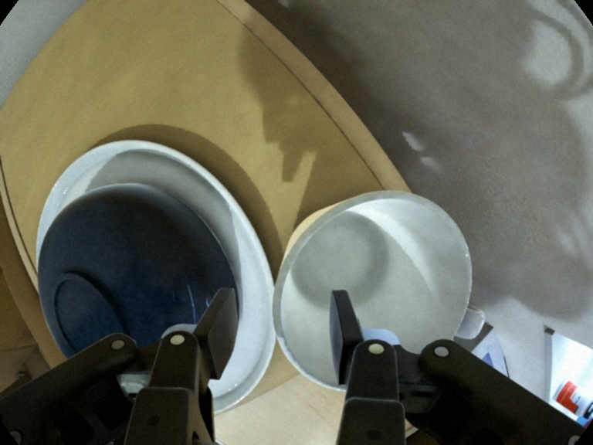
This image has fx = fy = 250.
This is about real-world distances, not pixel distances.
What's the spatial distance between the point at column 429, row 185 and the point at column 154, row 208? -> approximately 13.1 in
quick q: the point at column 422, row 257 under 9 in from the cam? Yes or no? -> yes
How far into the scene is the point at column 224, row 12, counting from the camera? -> approximately 6.6 in
